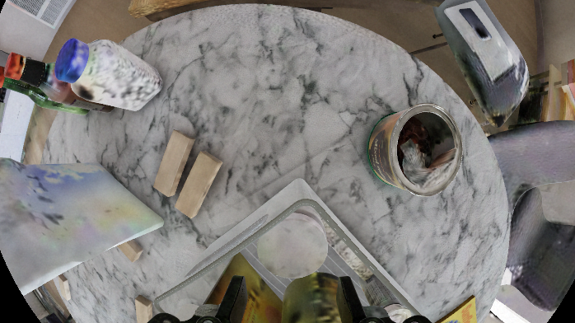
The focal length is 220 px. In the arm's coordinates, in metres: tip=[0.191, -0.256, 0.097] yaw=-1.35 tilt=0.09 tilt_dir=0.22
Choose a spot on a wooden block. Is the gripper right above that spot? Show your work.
Wooden block: pixel (173, 152)
Where the gripper would land: (291, 272)
Gap right in the image: about -0.133 m
Gap up in the image: about 0.078 m
Image right, in the arm's axes = (cos(yaw), sin(yaw)) = (cos(-1.35), sin(-1.35)) = (0.219, -0.976)
Image up, in the arm's axes = (-sin(yaw), cos(yaw)) = (0.976, 0.219)
Move = gap right * image right + gap up * image up = -0.133 * (0.219, -0.976) + 0.078 * (0.976, 0.219) = (0.047, 0.147) m
Target = tip + move = (0.191, -0.256) + (0.047, 0.147) = (0.238, -0.109) m
Distance to move = sqrt(0.047^2 + 0.147^2) = 0.154 m
Lined up (within 0.02 m)? 0.154 >= 0.02, so no
